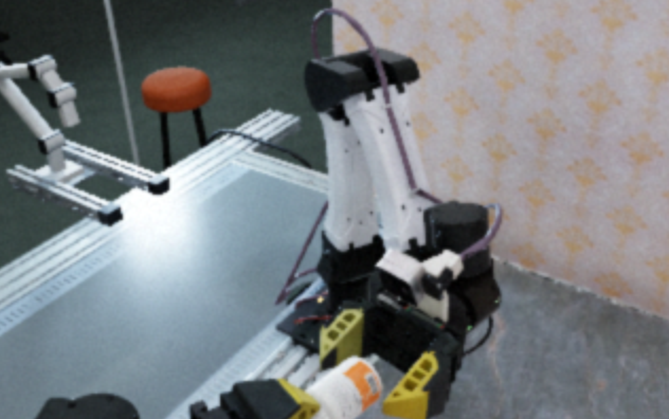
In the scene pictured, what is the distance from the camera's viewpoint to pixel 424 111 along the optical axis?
4.160 ft

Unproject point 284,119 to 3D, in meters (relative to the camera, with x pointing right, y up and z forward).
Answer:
(-0.111, 0.204, 1.693)

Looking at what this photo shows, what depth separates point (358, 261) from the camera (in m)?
1.014

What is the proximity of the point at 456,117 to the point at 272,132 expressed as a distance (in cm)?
54.0

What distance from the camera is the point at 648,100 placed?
1041 millimetres

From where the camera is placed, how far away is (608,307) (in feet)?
3.683

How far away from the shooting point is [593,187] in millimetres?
1153

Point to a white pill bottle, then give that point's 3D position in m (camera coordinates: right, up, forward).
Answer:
[365,386], at (0.026, -0.150, 0.646)

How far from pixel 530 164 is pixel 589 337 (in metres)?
0.288

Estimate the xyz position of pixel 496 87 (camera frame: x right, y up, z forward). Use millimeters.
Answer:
(253, 190, 1168)

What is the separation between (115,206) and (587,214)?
0.805m

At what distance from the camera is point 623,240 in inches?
45.92

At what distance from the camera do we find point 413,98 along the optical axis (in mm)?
1268

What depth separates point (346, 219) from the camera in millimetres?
977

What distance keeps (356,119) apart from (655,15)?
449mm
